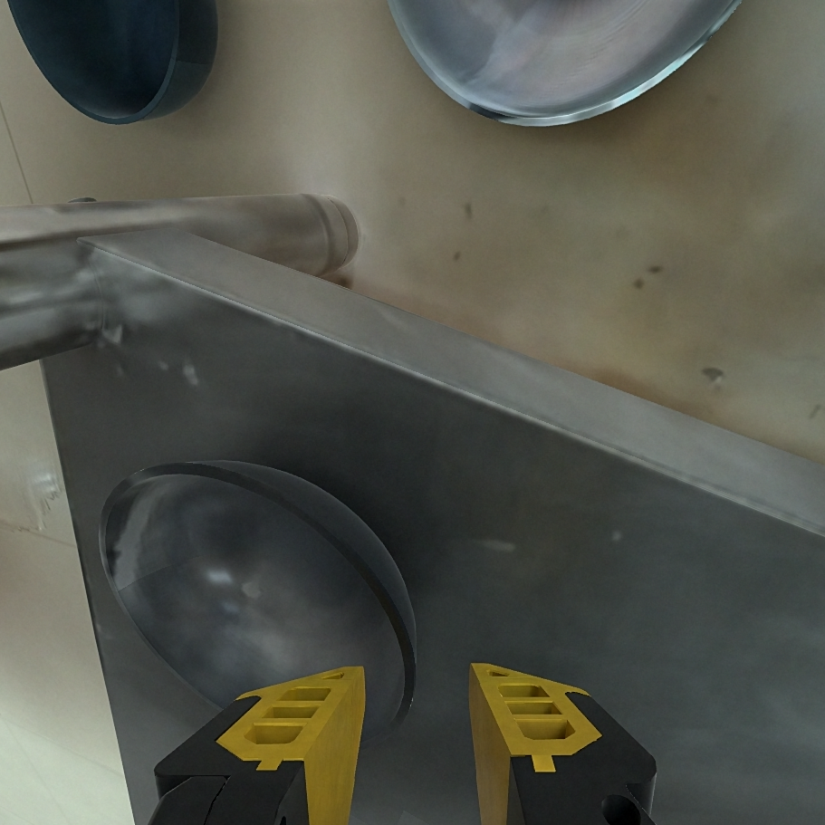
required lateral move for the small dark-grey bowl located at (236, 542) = Left
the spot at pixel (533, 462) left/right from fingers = Right 3.3 cm
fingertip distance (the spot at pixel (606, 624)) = 6.1 cm
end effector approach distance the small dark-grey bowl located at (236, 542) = 5.5 cm
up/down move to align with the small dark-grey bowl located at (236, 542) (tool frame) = Up 2.2 cm
